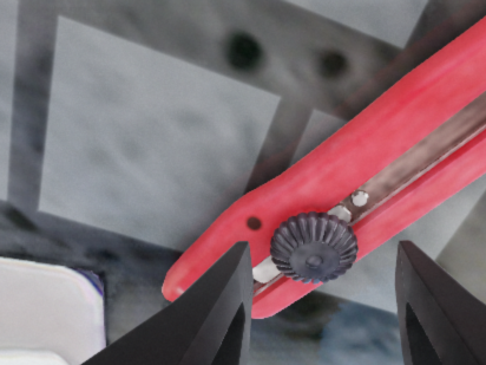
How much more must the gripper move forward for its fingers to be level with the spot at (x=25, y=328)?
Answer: 16 mm
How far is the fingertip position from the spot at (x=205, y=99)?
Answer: 49 mm
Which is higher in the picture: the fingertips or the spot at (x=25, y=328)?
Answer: the fingertips
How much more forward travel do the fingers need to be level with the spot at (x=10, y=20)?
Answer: 19 mm
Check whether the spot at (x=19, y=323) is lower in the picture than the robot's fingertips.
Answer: yes
